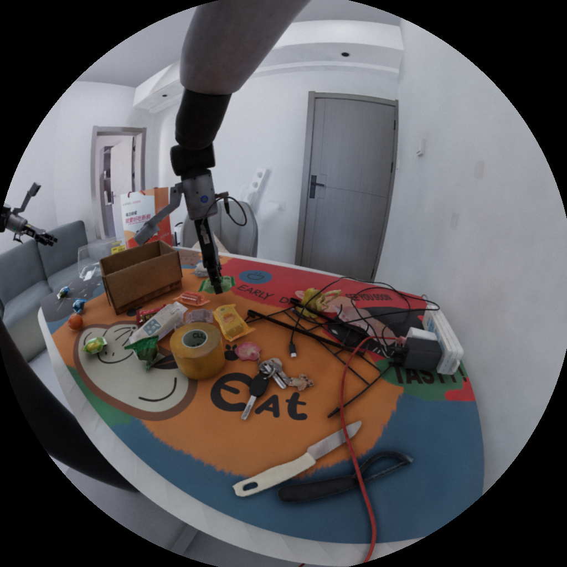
(1) How far does the black charger seen at [428, 357] lie from the point of view of this shot? Say it as you would aloud.
Solution: nine inches
(2) How far does the yellow tape roll seen at [196, 361] lie from the point of view of this shot? Say it as you would aloud.
Solution: nine inches
(3) How far does the white handled knife seen at [321, 447] lie from the point of view of this shot? Say it as you would aloud.
Solution: seven inches
(4) How far does the brown cardboard box seen at [159, 271] lie from the point of view of this shot? Say it as you would aloud.
Solution: sixteen inches
